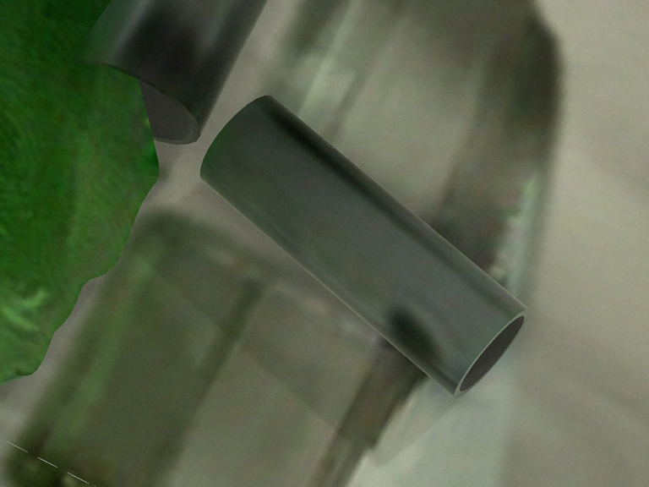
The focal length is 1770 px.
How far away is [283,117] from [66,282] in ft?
0.207

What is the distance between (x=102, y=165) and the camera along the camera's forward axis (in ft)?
1.370

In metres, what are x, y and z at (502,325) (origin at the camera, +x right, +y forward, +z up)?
(0.039, 0.391, -0.018)

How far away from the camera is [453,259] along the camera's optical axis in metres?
0.400

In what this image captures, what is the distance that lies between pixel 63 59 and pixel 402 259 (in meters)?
0.093

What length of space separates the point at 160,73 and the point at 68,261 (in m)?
0.048

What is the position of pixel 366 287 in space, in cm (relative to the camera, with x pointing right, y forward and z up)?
(0.9, 40.0, -1.0)

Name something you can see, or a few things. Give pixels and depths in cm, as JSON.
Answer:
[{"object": "dark gray pole", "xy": [463, 318], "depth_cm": 39.2}]

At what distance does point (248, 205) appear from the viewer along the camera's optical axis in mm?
412

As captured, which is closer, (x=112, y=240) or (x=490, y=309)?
(x=490, y=309)

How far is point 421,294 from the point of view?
0.395 metres

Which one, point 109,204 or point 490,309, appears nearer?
point 490,309

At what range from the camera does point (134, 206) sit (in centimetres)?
42.1

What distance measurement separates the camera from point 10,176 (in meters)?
0.407

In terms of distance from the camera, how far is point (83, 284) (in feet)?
1.338

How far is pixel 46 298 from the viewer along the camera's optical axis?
403 millimetres

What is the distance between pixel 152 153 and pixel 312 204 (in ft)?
0.151
